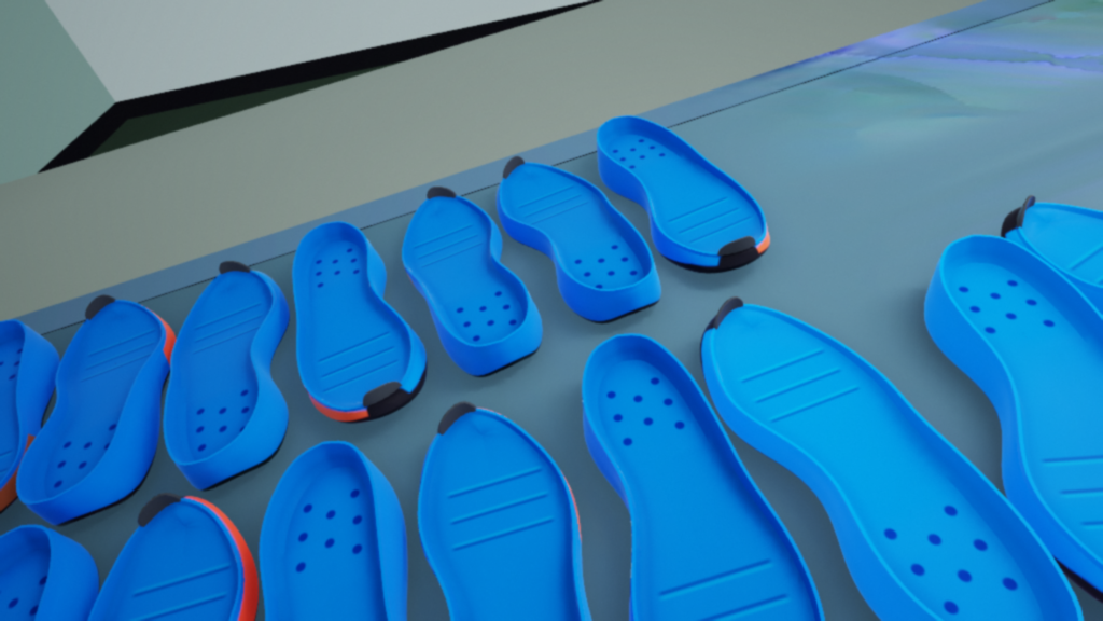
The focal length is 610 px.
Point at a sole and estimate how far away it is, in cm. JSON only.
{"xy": [466, 245], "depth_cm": 55.2}
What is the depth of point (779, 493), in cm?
34.6
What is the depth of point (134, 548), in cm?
37.4
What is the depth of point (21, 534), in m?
0.379
